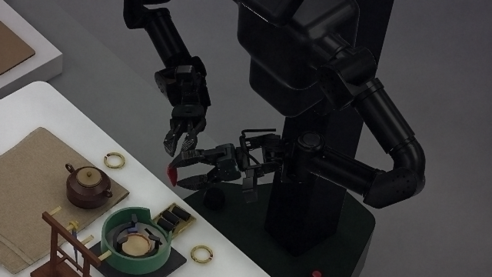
I'm wondering whether the kettle at [86, 188] is less wide than 0.3ft.
Answer: no
What's the depth of the kettle at [86, 188] in this frame?
Answer: I'd estimate 13.3ft.
Estimate, in the real 3D scene, the distance from the charcoal at [172, 216] to the red plate at [171, 173].
Answer: Just about 0.8ft.
what is distance between the kettle at [86, 188] and the peg stand at [53, 267]
Answer: I'd say 0.9ft.
